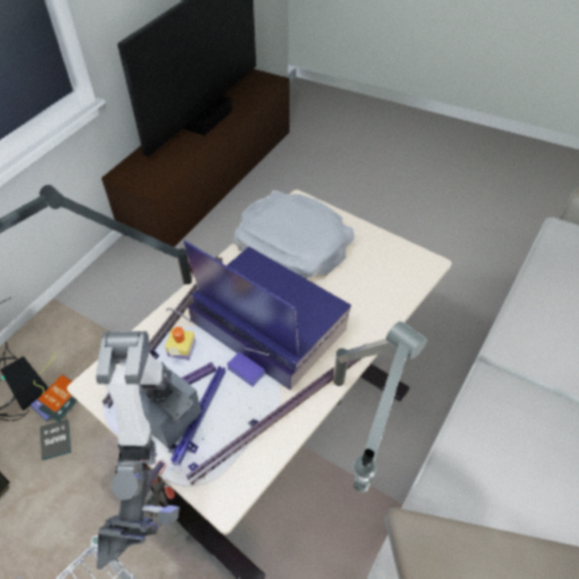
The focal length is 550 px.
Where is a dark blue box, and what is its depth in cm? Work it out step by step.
Location: (253, 278)
Edge pixels: (189, 261), (325, 339)
Span in pixels = √((325 - 189)² + (339 - 261)²) = 157 px
Actual span ≈ 46.8 cm
Distance = focal length · actual span / span in pixels = 550 · 46.8 / 157 = 163.9 cm
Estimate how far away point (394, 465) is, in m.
2.336
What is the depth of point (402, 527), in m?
1.578
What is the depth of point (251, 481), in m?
1.512
